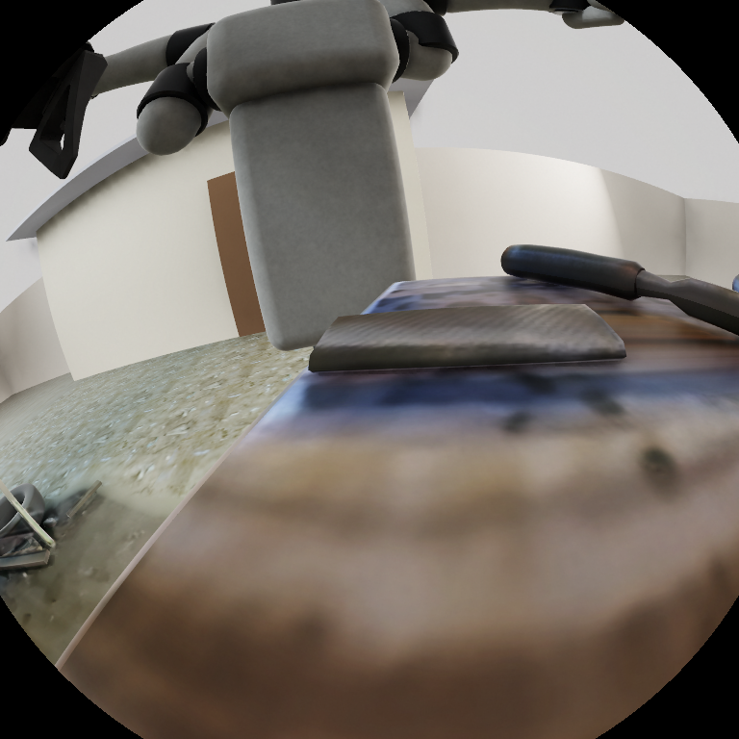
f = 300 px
From where the picture was taken, the curved grey-brown sheet at (580,335) is about 0.066 metres away.
From where the picture was taken, the spot at pixel (547,355) is about 0.065 metres away.
The Euclidean distance from the spot at pixel (404,363) to the curved grey-brown sheet at (580,335) measures 0.049 metres.
Seen from the camera, the dark handled chisel at (620,277) lies at a depth of 0.105 metres.
